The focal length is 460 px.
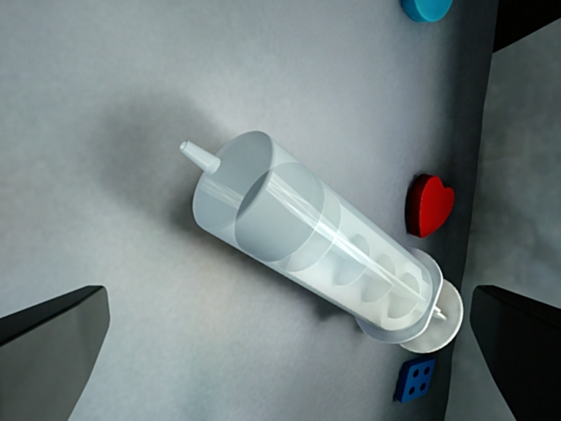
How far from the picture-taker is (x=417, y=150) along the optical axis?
1.384 feet

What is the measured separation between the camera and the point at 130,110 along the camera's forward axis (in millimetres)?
259

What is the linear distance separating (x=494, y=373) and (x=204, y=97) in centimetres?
23.4

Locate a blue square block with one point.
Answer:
(419, 379)

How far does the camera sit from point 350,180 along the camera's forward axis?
37.9cm

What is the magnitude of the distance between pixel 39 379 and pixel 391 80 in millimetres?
356

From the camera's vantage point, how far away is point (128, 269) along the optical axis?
28.1 cm

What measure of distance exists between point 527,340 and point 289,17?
0.272 meters

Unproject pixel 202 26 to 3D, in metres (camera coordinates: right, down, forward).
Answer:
(-0.046, -0.110, 0.272)

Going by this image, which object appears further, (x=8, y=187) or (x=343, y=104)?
(x=343, y=104)

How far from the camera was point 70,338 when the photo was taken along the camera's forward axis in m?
0.090

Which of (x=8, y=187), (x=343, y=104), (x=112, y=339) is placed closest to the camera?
(x=8, y=187)

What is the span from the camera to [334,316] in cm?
40.9

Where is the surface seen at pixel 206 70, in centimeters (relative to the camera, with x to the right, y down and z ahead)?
(-4.6, -8.6, 28.0)

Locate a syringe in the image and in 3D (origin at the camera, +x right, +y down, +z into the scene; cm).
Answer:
(253, 170), at (-1.5, -2.2, 24.8)

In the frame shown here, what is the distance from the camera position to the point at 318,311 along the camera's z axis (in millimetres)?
394

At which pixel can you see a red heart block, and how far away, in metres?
[424, 203], 0.424 metres

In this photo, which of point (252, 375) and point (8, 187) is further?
point (252, 375)

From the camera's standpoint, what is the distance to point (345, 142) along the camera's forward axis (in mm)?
365

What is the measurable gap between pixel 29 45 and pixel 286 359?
0.291m
